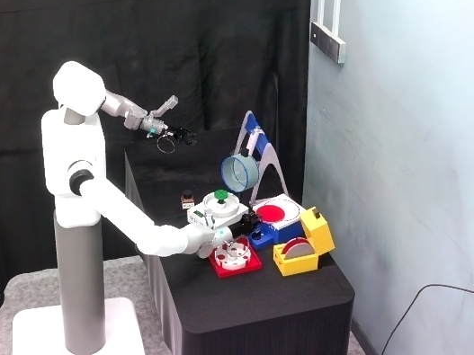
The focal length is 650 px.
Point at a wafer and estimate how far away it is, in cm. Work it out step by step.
Location: (300, 248)
Edges: (286, 253), (312, 247)
Size in pixels = sqrt((312 - 286)^2 + (253 - 247)^2) = 27 px
Physical size: about 9.7 cm
Distance from the camera = focal length * physical size / size in pixels = 650 * 9.7 / 27 = 233.5 cm
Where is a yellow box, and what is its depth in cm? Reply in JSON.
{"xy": [319, 235], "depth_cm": 220.3}
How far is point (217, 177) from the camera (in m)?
2.792
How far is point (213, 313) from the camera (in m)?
2.112
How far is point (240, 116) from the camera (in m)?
3.125
